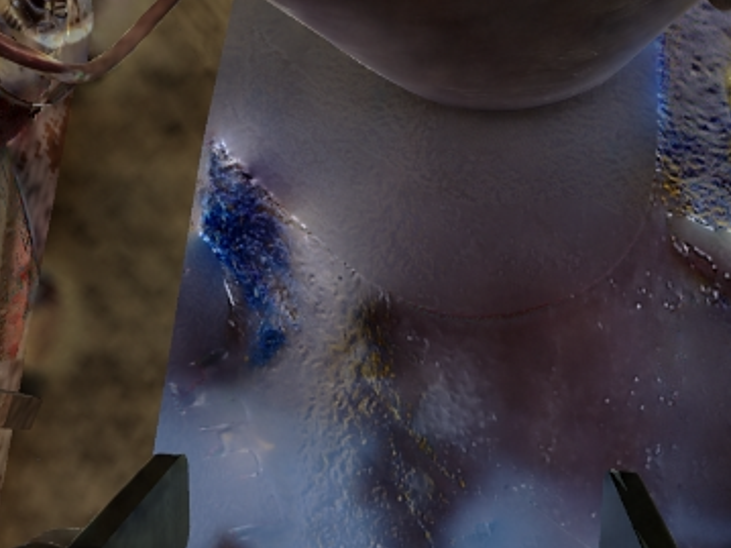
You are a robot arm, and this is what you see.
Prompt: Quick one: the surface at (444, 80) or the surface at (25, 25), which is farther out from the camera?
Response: the surface at (25, 25)

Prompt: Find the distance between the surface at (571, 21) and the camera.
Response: 33.5 centimetres

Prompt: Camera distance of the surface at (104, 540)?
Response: 12.1 centimetres

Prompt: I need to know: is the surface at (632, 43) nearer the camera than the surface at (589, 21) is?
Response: no

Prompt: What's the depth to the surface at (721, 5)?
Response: 29.3 centimetres

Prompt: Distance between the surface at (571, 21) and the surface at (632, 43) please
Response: 8.7 centimetres

